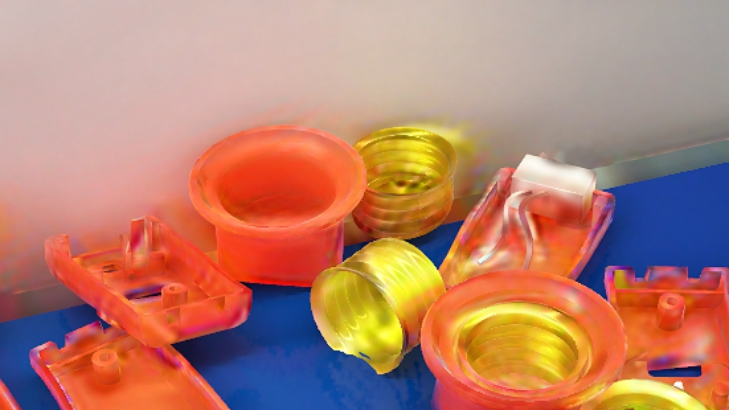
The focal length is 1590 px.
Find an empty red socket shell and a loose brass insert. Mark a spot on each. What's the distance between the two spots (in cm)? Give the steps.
Empty red socket shell: at (282, 189), depth ≈ 40.8 cm
Loose brass insert: at (375, 298), depth ≈ 38.4 cm
Gap across the image ≈ 3.5 cm
Depth gap = 40.8 - 38.4 = 2.4 cm
Straight-line distance = √(gap across the image² + depth gap²) = √(3.5² + 2.4²) = 4.2 cm
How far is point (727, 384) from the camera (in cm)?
35.4
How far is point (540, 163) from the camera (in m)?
0.398
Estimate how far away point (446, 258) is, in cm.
38.1
